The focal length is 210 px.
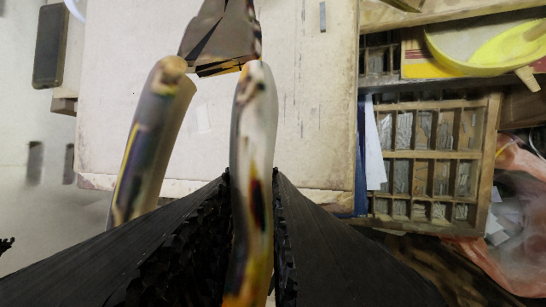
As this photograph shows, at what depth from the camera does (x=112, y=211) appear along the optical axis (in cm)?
8.3

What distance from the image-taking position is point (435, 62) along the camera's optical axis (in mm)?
313

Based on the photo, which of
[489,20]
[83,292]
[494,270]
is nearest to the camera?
[83,292]

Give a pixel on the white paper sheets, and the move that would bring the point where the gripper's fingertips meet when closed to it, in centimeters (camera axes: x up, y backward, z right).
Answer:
(372, 141), offset (3.8, -34.3, 22.0)

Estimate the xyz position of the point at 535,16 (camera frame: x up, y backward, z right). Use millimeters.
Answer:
(166, -255, 318)

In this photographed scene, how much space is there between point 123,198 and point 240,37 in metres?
0.09

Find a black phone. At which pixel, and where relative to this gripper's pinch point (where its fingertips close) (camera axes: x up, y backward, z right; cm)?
(43,63), offset (19.8, -32.6, -46.1)

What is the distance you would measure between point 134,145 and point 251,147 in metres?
0.05

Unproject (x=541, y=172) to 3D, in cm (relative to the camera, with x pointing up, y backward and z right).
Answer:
(-3.6, -39.9, 50.9)

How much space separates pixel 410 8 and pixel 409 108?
0.742 ft

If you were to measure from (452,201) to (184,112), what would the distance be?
0.53 m

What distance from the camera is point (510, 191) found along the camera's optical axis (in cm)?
55.4

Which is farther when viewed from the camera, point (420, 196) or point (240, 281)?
point (420, 196)

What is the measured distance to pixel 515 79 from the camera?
300mm

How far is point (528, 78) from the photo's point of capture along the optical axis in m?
0.27

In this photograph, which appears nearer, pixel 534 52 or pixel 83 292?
pixel 83 292

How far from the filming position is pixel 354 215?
1.548ft

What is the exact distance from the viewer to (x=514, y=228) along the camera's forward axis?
546 millimetres

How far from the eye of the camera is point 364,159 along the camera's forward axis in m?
0.45
